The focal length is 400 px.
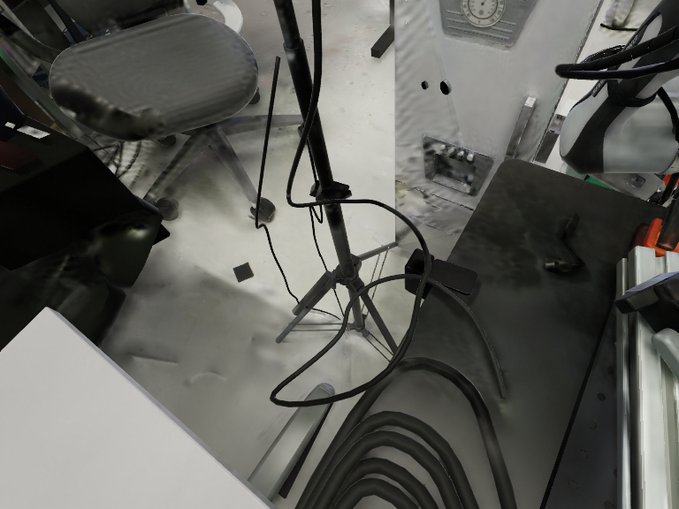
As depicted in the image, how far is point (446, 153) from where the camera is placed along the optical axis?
2.459ft

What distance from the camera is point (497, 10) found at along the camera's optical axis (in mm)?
497

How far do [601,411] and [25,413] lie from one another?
0.61 meters

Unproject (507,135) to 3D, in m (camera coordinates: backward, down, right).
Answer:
(-0.646, -0.194, 0.273)

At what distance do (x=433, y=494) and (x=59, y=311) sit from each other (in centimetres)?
114.0

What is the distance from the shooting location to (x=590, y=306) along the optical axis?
384mm

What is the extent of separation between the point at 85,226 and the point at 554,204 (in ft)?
4.06

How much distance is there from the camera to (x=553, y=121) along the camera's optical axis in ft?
2.15

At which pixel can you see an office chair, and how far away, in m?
(143, 88), 0.998 m

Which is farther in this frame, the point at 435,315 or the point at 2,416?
the point at 2,416

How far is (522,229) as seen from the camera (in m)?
0.43

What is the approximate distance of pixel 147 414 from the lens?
44.9cm

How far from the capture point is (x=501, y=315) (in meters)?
0.39

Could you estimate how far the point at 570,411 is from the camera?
34.3 cm

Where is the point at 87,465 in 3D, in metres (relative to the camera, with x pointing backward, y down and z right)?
(-0.431, 0.230, -0.275)

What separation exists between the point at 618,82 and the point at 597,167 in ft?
0.38

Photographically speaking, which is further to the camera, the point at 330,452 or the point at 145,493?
the point at 145,493

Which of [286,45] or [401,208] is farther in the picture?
[401,208]
